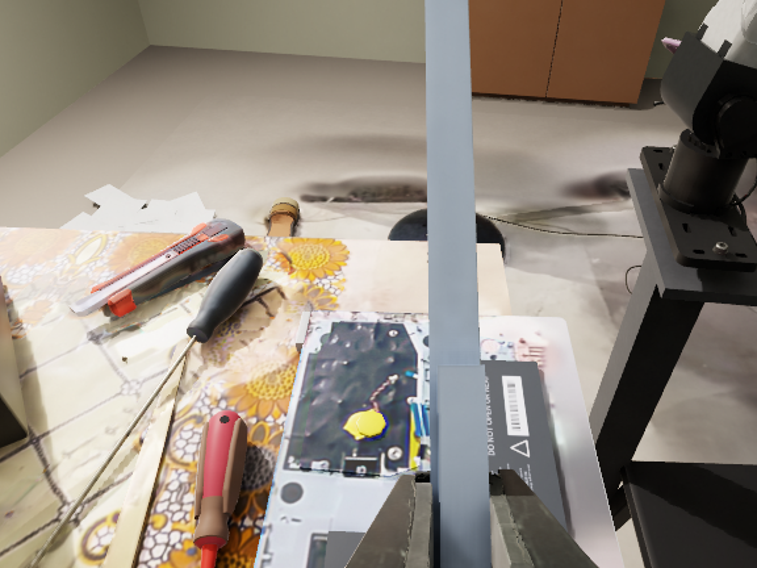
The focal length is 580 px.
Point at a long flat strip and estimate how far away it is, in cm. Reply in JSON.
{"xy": [151, 449], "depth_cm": 39.8}
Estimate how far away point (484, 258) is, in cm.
56.9
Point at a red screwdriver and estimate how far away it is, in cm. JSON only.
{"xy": [221, 460], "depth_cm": 36.7}
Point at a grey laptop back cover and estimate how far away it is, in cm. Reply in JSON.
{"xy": [458, 278], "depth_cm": 9.9}
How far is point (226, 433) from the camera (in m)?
0.381
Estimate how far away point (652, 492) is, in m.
0.790
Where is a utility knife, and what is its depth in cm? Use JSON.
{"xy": [189, 250], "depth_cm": 53.5}
